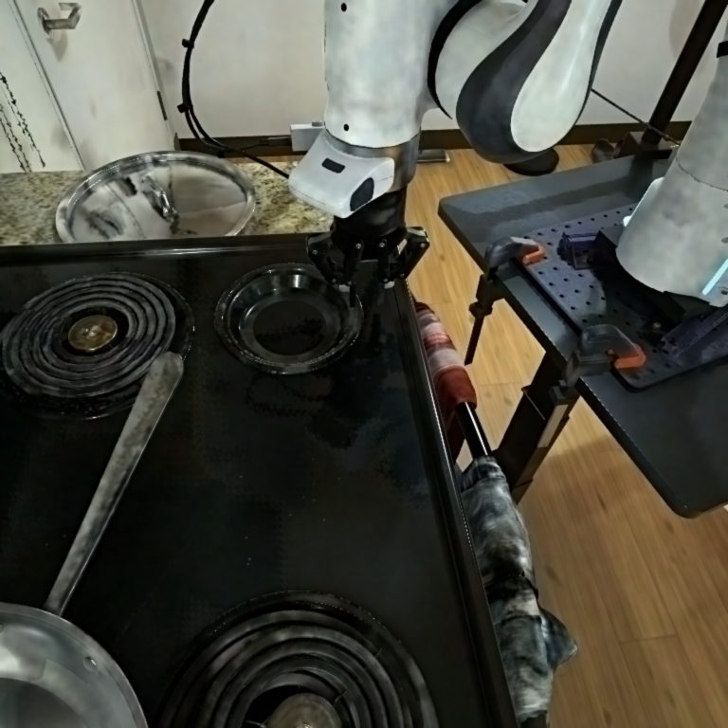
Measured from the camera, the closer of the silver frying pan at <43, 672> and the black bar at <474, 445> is the silver frying pan.
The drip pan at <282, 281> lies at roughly 71.4 centimeters from the camera.
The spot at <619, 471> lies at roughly 156.9 centimeters from the camera.
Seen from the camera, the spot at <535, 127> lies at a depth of 38.6 centimeters.
